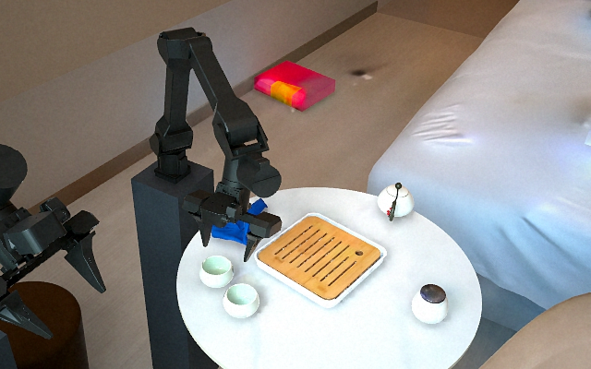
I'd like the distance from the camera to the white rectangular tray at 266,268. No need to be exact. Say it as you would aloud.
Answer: four feet
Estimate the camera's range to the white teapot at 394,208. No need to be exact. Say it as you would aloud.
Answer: five feet
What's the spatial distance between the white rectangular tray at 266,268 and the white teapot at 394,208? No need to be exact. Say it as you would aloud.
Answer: one foot
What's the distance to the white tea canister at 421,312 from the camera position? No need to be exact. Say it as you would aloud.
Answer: four feet
